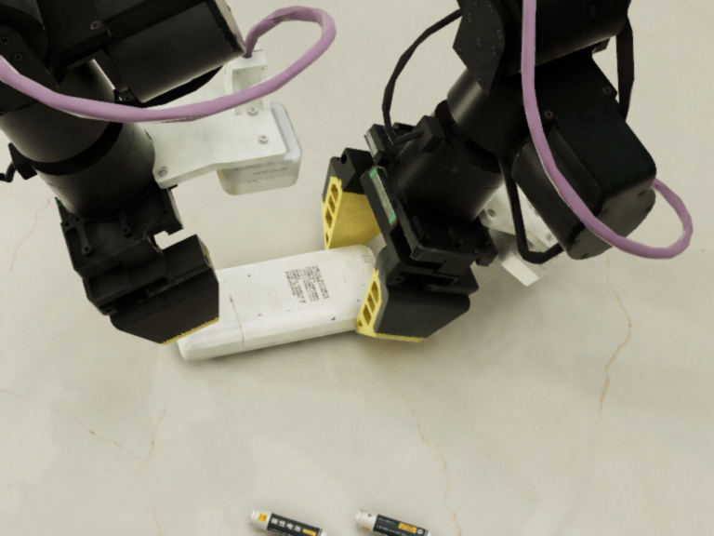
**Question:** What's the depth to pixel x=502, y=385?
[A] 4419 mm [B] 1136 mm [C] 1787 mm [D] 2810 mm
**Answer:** [B] 1136 mm

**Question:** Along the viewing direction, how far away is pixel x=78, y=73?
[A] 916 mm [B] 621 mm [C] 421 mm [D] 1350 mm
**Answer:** [A] 916 mm

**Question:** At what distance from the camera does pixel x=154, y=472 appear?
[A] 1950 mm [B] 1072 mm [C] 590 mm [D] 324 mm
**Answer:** [B] 1072 mm

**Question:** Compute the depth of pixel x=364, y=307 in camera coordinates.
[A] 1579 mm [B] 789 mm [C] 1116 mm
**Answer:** [C] 1116 mm

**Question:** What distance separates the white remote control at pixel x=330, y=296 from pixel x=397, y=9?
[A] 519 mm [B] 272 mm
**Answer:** [B] 272 mm

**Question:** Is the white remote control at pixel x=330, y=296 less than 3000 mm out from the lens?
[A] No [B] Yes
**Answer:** [B] Yes

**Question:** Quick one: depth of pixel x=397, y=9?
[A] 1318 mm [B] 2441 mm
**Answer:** [A] 1318 mm

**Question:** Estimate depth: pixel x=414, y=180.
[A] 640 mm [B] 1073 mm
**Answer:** [B] 1073 mm

